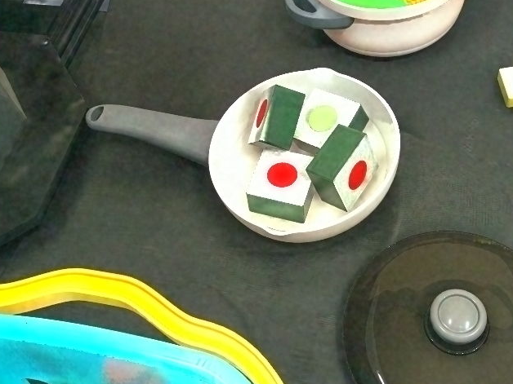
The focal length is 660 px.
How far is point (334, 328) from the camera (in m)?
0.364
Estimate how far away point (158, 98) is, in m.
0.476
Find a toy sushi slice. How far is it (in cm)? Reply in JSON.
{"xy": [341, 170], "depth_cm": 36.9}
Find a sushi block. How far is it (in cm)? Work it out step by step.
Pixel: (292, 199)
Edges: (274, 217), (289, 152)
Apparent size = sqrt((289 - 274)**2 + (217 - 152)**2) = 67 px
Actual size ~ 4.1 cm
Depth = focal length * actual size / apparent size = 660 * 4.1 / 67 = 40.4 cm
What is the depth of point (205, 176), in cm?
43.2
